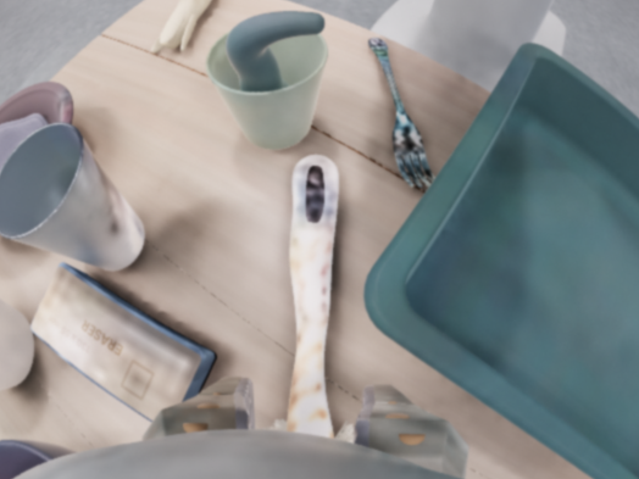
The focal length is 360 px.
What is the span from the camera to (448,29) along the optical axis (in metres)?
0.47

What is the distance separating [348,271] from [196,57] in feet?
0.85

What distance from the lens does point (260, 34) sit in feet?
0.47

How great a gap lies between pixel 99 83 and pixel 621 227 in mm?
534

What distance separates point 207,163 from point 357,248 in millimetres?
133

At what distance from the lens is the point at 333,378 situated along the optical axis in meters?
0.21

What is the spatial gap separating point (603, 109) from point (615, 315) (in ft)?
0.56

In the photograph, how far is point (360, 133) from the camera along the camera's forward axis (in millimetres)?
280

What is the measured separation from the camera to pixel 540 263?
237 mm

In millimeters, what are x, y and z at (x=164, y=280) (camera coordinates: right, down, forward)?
(-110, 28, 237)

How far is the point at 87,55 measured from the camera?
1.097 ft

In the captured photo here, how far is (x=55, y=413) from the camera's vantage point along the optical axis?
200 millimetres

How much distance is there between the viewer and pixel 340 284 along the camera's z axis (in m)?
0.24

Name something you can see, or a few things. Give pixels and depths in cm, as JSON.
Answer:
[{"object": "green tray", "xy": [495, 295], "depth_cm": 22.9}, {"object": "metal cup", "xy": [79, 221], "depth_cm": 16.3}, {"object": "block eraser", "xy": [112, 347], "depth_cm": 19.0}, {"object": "brush", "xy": [320, 170], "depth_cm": 25.0}, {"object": "curved tapered toy", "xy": [257, 39], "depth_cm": 14.7}]

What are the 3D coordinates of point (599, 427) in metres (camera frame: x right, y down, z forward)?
(0.215, 0.139, 0.191)

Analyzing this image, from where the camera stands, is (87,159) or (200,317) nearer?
(87,159)

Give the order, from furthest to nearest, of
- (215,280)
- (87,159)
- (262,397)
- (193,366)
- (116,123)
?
1. (116,123)
2. (215,280)
3. (262,397)
4. (193,366)
5. (87,159)

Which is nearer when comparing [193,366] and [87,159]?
[87,159]
